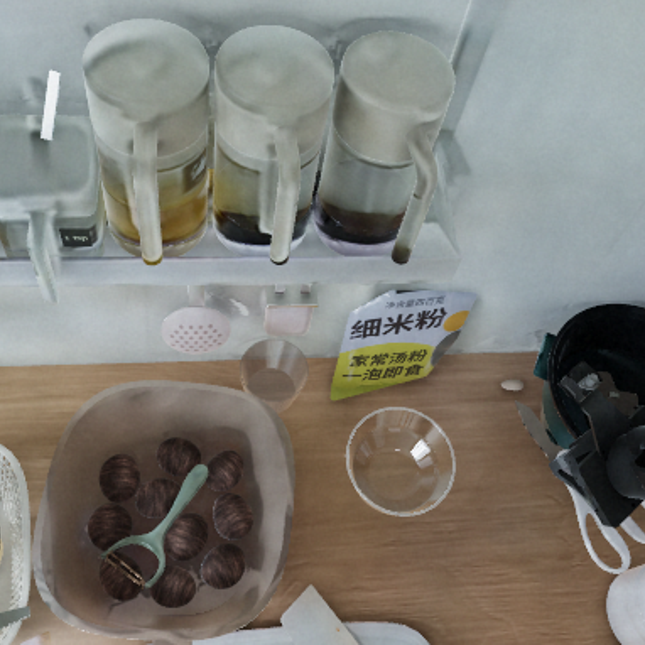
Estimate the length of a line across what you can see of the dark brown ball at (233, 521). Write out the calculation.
True size ≈ 4.7 cm
Edges: (233, 493), (233, 539)
Size in the image = 539 − 493 = 46 px
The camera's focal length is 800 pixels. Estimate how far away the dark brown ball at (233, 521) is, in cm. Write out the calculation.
Depth = focal length × true size ÷ size in the image = 800 × 4.7 ÷ 46 = 81.7 cm
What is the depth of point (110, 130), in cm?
50.4
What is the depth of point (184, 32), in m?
0.516
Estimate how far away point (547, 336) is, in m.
0.942
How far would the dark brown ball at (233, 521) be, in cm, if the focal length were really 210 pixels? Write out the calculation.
Depth = focal length × true size ÷ size in the image = 210 × 4.7 ÷ 46 = 21.5 cm
